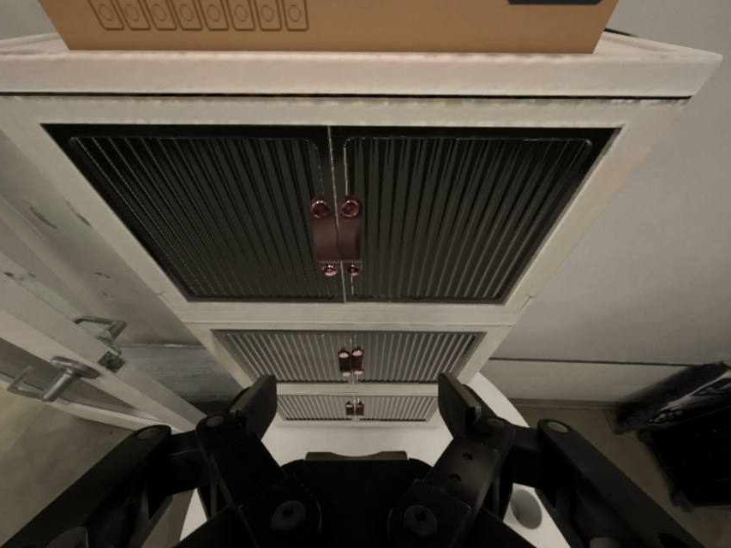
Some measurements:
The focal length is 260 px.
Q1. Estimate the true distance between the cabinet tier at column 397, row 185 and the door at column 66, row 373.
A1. 32.0 inches

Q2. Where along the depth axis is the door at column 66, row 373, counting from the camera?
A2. 22.6 inches

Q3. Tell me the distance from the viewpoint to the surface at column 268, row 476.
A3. 2.6 inches

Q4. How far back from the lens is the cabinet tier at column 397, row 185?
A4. 8.5 inches

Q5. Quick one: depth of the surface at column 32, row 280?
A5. 32.9 inches

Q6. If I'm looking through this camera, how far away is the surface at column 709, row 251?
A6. 25.0 inches

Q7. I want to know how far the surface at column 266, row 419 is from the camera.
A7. 4.9 inches

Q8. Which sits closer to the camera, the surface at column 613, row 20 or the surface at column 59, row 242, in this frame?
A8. the surface at column 613, row 20

